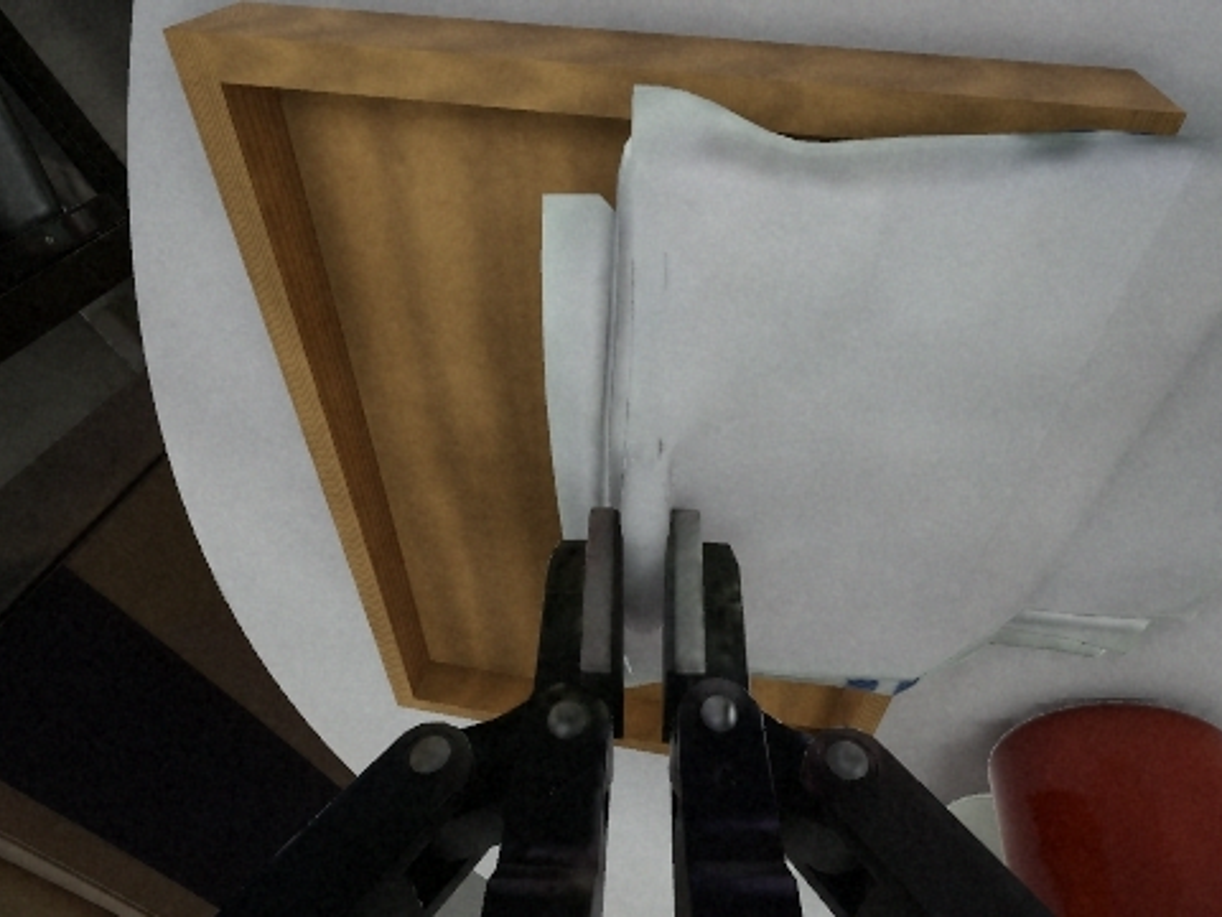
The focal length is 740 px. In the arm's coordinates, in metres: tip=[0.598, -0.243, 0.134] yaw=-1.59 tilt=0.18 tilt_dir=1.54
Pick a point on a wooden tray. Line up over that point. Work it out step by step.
Wooden tray: pixel (581, 57)
Spot straight below the gripper: (675, 388)
Offset right in the picture ≈ -0.017 m
Offset up in the picture ≈ 0.076 m
Picture right, in the arm's axes = (cos(yaw), sin(yaw)) = (cos(-1.59), sin(-1.59)) = (-0.019, -1.000)
Picture up, in the arm's axes = (-sin(yaw), cos(yaw)) = (1.000, -0.019)
Move = offset right × picture right + offset up × picture up = -0.017 × (-0.019, -1.000) + 0.076 × (1.000, -0.019) = (0.076, 0.016) m
Target = tip + move = (0.598, -0.243) + (0.076, 0.016) = (0.674, -0.227) m
Distance to move = √(0.076² + 0.016²) = 0.078 m
Lined up before the move (within 0.02 m)? 0.078 ≥ 0.02, so no
